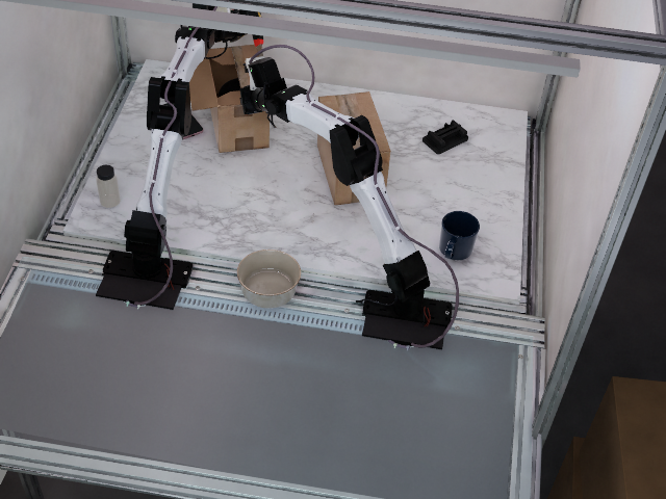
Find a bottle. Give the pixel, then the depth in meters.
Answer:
(107, 186), 2.388 meters

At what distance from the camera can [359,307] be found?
227.0cm

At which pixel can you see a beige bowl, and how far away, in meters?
(272, 271), 2.321 meters

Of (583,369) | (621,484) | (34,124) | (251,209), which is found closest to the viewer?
(621,484)

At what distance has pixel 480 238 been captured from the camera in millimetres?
2437

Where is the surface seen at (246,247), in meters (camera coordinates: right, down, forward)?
(-0.209, -0.004, 2.378)

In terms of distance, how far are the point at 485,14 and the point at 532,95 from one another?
4.666ft

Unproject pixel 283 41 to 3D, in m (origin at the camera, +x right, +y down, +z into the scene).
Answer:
(-0.137, -0.580, 2.745)

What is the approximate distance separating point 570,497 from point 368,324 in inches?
25.79

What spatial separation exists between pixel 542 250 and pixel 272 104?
77.8cm

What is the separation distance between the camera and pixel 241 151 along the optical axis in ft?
8.565

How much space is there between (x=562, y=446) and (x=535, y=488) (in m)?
1.034

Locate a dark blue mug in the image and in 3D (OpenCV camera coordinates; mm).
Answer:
[462,237], at (303, -28, 2315)

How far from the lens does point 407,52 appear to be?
4.744 feet

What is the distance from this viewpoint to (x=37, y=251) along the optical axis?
2.338m

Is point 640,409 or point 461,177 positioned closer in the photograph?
point 640,409

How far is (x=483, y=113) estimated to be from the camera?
9.069ft

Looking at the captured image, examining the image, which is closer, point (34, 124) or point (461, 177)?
point (34, 124)

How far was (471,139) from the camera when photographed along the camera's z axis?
8.815ft

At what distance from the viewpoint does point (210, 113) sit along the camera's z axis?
2.707 meters
